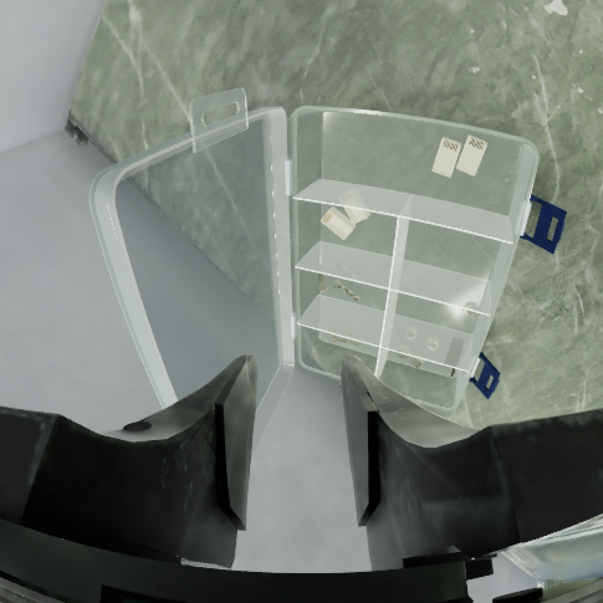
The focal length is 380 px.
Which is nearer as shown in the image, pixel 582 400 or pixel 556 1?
pixel 556 1

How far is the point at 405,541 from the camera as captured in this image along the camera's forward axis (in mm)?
58

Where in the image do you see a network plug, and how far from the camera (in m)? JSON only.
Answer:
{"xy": [445, 151], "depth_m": 0.190}

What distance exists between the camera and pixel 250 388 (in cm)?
13.4

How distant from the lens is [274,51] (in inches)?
8.11

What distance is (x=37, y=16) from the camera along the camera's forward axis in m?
0.190

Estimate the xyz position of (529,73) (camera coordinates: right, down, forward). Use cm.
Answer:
(12.2, -12.6, 15.2)

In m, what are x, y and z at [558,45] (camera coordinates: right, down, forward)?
(0.135, -0.140, 0.134)

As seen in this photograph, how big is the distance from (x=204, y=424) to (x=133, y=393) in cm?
22.0

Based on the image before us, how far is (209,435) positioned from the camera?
8.5 cm

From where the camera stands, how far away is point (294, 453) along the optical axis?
32.7 cm

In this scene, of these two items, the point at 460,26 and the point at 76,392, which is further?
the point at 76,392

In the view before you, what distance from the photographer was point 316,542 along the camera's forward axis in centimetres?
29.0

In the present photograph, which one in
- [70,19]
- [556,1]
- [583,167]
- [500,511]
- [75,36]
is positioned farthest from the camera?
[75,36]

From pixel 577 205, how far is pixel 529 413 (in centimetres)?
18.6

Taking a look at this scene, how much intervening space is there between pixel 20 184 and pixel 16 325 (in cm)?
14.9

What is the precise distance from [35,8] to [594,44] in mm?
383

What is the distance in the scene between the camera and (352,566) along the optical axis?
0.295 m
